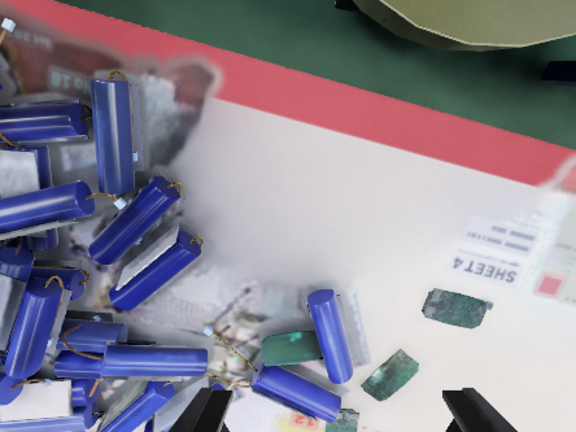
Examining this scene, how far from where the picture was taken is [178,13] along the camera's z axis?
94.1 centimetres

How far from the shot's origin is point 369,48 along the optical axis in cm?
93.6

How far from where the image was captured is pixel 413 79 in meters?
0.949

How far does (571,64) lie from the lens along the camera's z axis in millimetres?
832

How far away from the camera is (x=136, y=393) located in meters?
0.314

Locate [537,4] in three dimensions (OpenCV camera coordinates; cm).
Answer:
(33.9, -28.3, 57.6)

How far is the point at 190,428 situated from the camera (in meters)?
0.139

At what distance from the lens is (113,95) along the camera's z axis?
0.248 metres

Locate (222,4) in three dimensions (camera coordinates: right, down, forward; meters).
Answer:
(-0.127, -0.436, 0.930)

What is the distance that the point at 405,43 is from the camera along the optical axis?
928mm

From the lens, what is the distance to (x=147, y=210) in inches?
10.48

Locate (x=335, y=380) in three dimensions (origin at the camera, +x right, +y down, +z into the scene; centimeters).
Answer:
(3.5, 11.2, 29.7)
